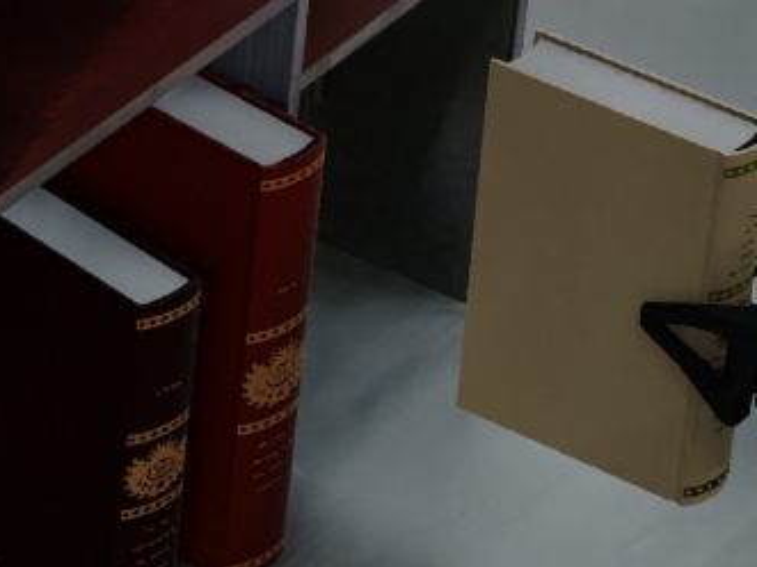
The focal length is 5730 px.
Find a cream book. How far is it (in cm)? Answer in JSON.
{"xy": [657, 202], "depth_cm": 304.7}
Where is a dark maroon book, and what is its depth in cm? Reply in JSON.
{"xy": [51, 293], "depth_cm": 307.5}
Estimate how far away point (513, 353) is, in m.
3.158
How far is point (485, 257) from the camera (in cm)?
314.1
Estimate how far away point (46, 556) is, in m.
3.165
